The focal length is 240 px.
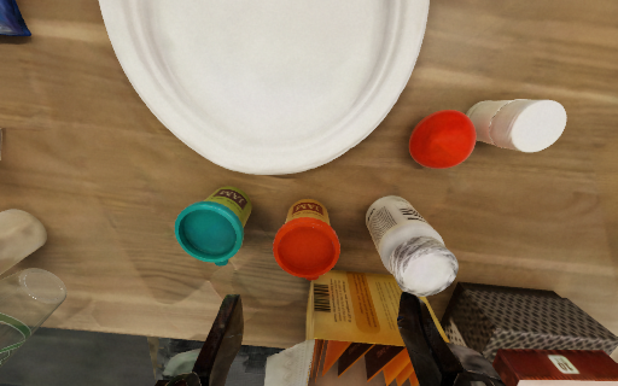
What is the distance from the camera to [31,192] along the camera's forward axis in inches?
9.04

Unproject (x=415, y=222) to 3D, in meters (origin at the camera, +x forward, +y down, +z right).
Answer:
(0.173, 0.022, 0.078)

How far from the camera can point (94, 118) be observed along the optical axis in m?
0.20

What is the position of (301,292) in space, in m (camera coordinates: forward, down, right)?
(0.269, 0.113, -0.009)

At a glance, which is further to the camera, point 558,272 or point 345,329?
point 558,272

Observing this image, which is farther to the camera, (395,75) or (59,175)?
(59,175)

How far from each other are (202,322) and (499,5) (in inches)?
16.23

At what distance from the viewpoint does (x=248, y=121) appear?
201 mm

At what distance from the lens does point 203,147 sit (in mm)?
189

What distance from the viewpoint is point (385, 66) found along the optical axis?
172 mm

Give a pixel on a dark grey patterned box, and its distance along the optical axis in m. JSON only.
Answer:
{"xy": [503, 322], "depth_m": 0.208}

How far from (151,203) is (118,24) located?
0.14m

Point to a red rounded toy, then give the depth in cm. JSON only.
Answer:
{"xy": [452, 146], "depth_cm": 16.4}

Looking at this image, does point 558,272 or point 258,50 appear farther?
point 558,272

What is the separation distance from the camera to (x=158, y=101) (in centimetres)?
17.8

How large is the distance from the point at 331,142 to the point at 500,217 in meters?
0.18

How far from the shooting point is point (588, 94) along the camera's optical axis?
189mm

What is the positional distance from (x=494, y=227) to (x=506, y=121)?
12.6 centimetres

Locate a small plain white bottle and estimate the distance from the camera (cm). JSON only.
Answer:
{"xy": [487, 109], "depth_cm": 17.5}

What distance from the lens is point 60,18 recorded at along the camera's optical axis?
17.7cm
